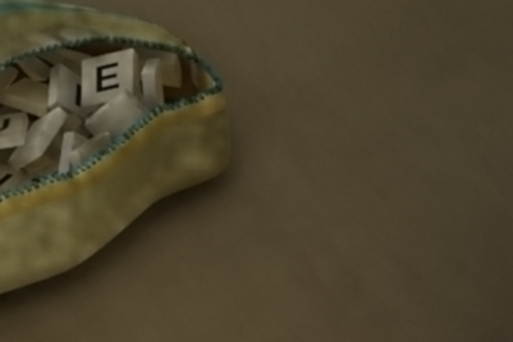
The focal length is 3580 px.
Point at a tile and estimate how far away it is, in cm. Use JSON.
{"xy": [117, 65], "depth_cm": 118.9}
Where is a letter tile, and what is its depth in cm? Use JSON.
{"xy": [14, 124], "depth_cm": 118.8}
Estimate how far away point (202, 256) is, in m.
1.173
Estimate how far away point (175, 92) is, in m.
1.216
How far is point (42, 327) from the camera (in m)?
1.154
